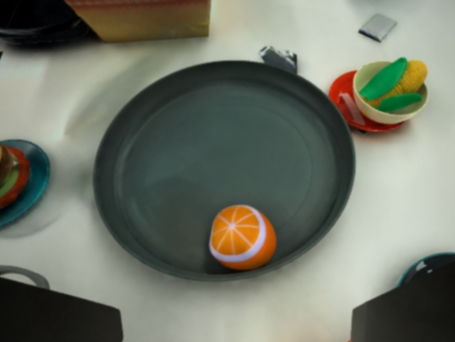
Input: Tell me how much farther the gripper must advance to line up with the grey plate at (206, 150). A rough figure will do. Write numbers in words.
Output: twenty-six centimetres
Input: The grey plate at (206, 150) - up or down from the gripper axis in the wrist image?
Output: up
Input: Estimate the sideways and vertical offset of the surface at (167, 109) from the gripper's line of sight. A rough figure will do. Write numbers in words.
Output: left by eleven centimetres, then up by five centimetres
Input: Operator question: is the grey plate at (206, 150) on the right of the gripper?
Output: no
Input: What is the depth gap between the gripper fingertips and the orange slice at (245, 233), along the approach direction only? A rough figure will do. Write numbers in words.
Output: fifteen centimetres
Input: Determine if the end effector, advanced 20 centimetres along its pointing direction, would still be short of the surface at (167, 109).
Output: yes
